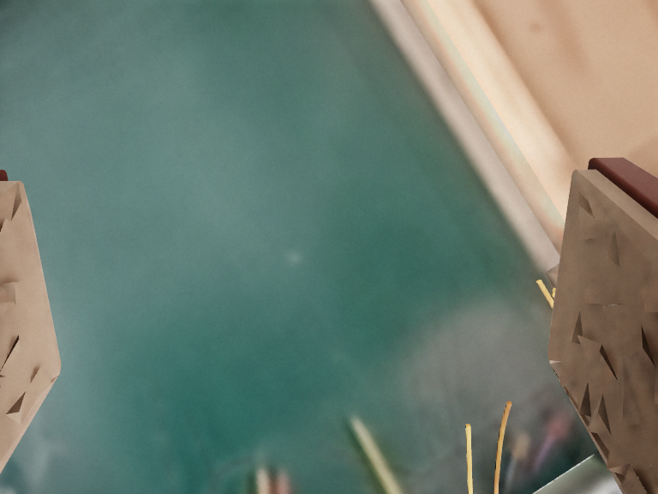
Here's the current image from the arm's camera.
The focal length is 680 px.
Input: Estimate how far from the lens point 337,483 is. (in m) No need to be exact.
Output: Around 0.26 m
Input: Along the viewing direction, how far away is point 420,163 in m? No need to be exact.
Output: Around 0.26 m
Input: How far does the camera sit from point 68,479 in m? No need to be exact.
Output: Around 0.25 m
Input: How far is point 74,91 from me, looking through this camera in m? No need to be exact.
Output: Around 0.25 m
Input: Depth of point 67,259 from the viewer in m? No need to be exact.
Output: Around 0.25 m
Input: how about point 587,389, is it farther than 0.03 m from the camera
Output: Yes
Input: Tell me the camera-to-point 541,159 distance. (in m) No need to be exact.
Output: Around 0.24 m
